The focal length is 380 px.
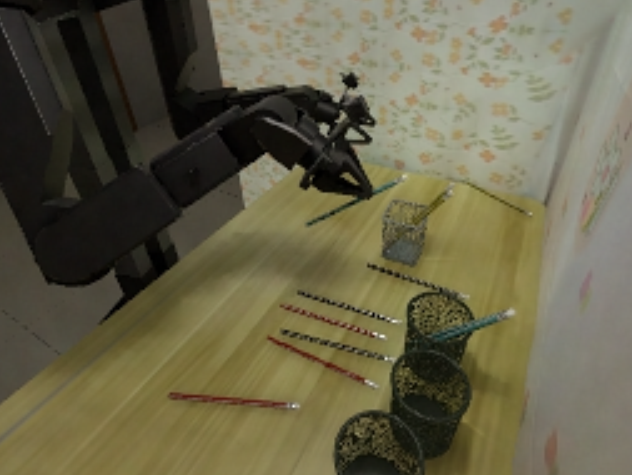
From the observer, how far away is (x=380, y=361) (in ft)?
1.892

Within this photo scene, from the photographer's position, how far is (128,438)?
50.7 centimetres

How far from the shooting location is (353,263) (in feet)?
2.427

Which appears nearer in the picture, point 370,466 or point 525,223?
point 370,466

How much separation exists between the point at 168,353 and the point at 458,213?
0.648 metres

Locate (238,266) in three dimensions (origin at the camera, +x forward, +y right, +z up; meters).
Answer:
(0.748, -0.153, -0.052)

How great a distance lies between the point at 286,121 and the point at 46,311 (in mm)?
1704

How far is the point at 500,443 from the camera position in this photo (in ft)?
1.590

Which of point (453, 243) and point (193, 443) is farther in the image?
point (453, 243)

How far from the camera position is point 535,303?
0.646 meters

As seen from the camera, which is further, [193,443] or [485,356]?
[485,356]

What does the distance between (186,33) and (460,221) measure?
731 mm

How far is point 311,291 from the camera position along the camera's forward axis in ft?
2.261

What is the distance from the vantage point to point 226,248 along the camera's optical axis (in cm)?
79.1

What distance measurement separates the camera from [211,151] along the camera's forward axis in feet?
1.676

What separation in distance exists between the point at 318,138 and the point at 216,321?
0.351m

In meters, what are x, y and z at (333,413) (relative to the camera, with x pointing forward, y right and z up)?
(0.521, 0.023, -0.228)

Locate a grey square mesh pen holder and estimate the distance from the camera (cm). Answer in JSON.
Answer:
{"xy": [410, 261], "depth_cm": 71.9}
